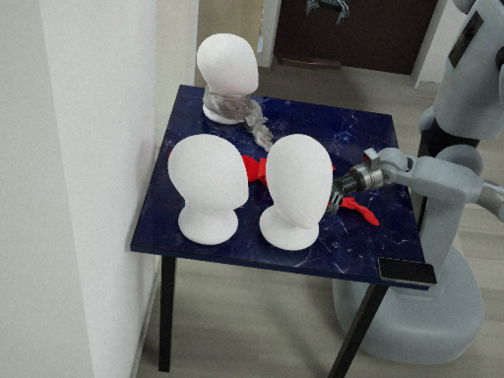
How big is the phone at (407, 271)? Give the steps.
Physical span ≈ 16.0 cm
Endpoints: (378, 268), (435, 275)
Apparent span = √((435 - 378)² + (275 - 268)²) = 57 px
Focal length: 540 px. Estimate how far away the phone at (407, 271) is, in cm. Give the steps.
Distance from the camera = focal length × physical span / apparent span = 540 × 16.0 / 57 = 151.6 cm
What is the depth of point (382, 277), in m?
1.431
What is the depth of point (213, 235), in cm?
143.5
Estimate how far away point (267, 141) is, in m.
1.792
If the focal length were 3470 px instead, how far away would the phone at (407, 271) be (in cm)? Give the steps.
Distance from the camera = focal length × physical span / apparent span = 3470 × 16.0 / 57 = 974.0 cm
